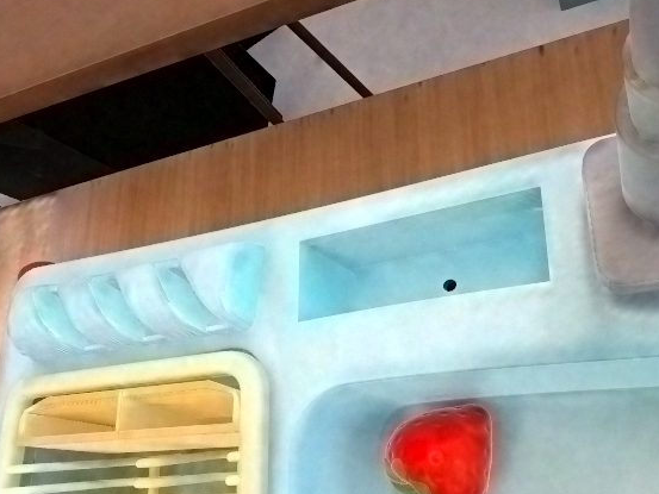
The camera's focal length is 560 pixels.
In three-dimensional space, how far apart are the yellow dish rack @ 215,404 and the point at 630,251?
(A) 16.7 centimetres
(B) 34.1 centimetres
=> (A) 16.7 centimetres
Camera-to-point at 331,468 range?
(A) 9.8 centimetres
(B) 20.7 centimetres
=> (B) 20.7 centimetres
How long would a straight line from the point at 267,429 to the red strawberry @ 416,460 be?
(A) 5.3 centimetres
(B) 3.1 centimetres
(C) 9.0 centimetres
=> (A) 5.3 centimetres
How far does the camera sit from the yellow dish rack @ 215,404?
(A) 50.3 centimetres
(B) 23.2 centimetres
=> (B) 23.2 centimetres
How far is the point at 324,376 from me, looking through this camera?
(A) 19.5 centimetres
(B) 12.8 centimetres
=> (A) 19.5 centimetres
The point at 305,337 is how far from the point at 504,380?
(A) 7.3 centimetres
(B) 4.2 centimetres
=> (A) 7.3 centimetres
